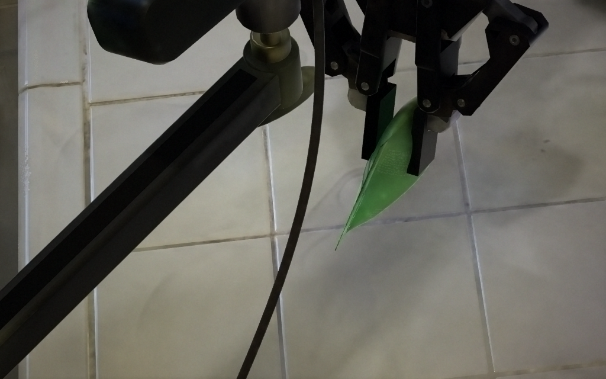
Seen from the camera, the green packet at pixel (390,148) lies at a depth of 1.23 m.
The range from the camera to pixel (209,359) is 1.33 m.
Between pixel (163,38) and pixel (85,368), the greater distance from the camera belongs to pixel (85,368).
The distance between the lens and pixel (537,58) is 1.45 m.
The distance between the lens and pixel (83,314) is 1.36 m.
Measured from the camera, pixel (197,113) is 1.01 m away.
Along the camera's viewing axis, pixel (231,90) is 1.02 m out.
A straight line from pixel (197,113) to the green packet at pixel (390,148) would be 0.23 m long.
